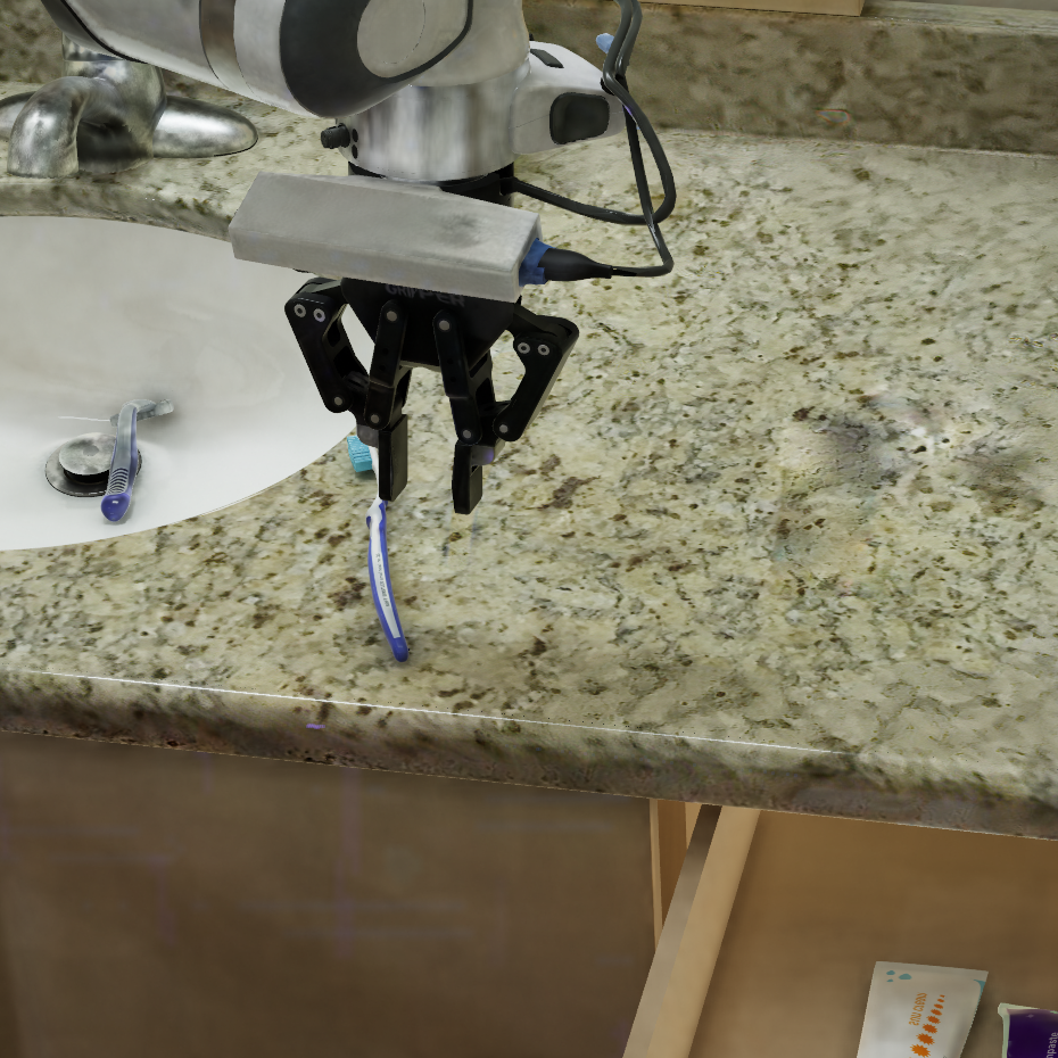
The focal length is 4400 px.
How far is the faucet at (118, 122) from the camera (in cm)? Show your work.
True size: about 6.2 cm
Edges: (113, 61), (123, 170)
Apparent size = sqrt((123 - 113)^2 + (170 - 61)^2) = 109 px
Depth = focal length * true size / apparent size = 4400 * 6.2 / 109 = 250.3 cm
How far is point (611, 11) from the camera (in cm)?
242.9
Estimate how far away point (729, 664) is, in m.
2.06
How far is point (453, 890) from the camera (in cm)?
213.2
